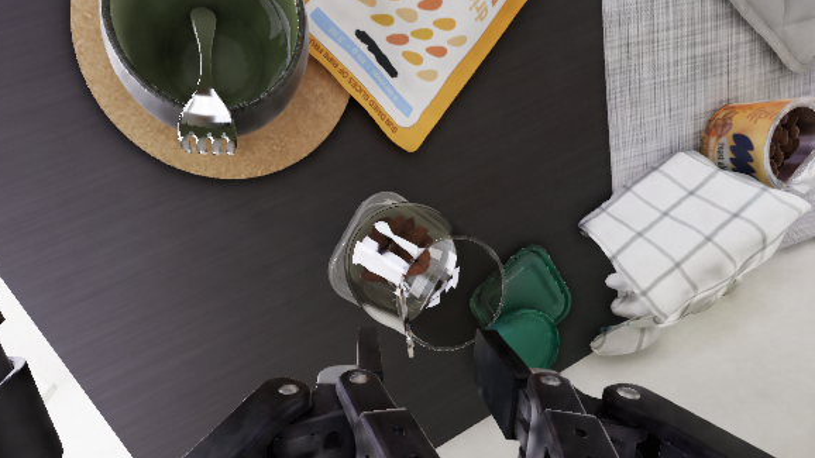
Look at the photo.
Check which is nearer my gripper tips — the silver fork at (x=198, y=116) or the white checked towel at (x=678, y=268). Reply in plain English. Of the silver fork at (x=198, y=116) and the white checked towel at (x=678, y=268), the one with less distance to the fingertips is the silver fork.
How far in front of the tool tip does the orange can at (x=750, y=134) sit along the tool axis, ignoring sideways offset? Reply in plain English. Along the tool axis, the orange can at (x=750, y=134) sits beyond the tool tip by 9.8 in.
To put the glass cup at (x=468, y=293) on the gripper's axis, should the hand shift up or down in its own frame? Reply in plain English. For pointing at the glass cup at (x=468, y=293), the required vertical shift in the end effector's frame is down.
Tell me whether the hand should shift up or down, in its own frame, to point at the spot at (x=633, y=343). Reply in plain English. For pointing at the spot at (x=633, y=343), the required vertical shift in the end effector's frame is down.
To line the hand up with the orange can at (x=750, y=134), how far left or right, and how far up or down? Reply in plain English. Aiming the tool tip at the orange can at (x=750, y=134) without moving forward requires 13.3 in to the right and 3.5 in up.
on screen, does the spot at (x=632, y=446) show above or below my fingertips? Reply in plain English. The spot at (x=632, y=446) appears below the fingertips in the camera image.
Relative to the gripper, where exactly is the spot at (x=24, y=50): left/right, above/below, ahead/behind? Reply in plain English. In the tool frame, the spot at (x=24, y=50) is offset from the fingertips by 9.0 in to the left, 5.3 in up and 5.8 in forward.
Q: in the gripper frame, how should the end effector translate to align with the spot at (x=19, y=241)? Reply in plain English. To face the spot at (x=19, y=241) head-on, the hand should translate 9.8 in to the left and 0.6 in up.
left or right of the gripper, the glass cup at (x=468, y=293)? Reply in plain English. Horizontally, the glass cup at (x=468, y=293) is offset from the gripper to the right.
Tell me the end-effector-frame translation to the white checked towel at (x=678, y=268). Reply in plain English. In the end effector's own frame, reaching the white checked towel at (x=678, y=268) takes a move of 10.1 in to the right, 1.0 in down and 8.1 in forward.
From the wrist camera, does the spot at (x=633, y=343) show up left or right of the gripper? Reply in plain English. In this image, the spot at (x=633, y=343) sits on the gripper's right.
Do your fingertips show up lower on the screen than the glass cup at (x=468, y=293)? Yes.
